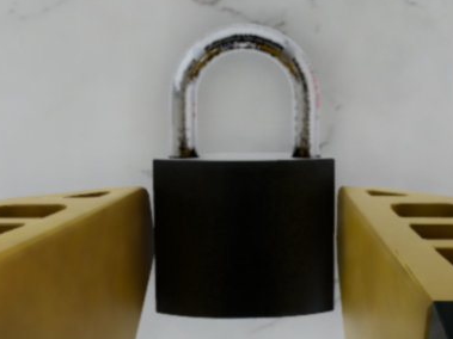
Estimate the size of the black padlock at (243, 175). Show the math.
Real span ~ 5.1 cm
Opposite edges: (243, 24), (243, 318)
Apparent span = 318 - 24 = 294 px
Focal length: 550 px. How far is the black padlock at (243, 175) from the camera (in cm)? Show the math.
Depth = focal length * real span / apparent span = 550 * 5.1 / 294 = 9.5 cm
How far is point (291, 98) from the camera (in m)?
0.143
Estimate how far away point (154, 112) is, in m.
0.142
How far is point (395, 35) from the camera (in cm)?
14.1
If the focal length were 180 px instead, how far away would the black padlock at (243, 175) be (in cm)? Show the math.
Depth = focal length * real span / apparent span = 180 * 5.1 / 294 = 3.1 cm
